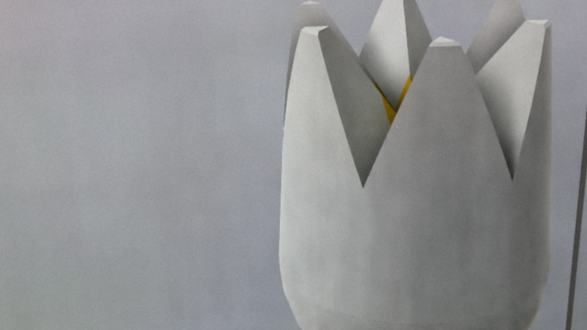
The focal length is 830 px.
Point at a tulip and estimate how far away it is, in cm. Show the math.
Location: (420, 293)
Endpoints: (280, 198), (551, 200)
Size in pixels = √((551 - 280)² + (200 - 198)²) = 271 px
Real size ≈ 2.6 cm
Depth = focal length × real size / size in pixels = 830 × 2.6 / 271 = 8.0 cm
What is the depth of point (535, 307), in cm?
8.3
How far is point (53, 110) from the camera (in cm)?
31.4
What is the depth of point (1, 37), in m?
0.298
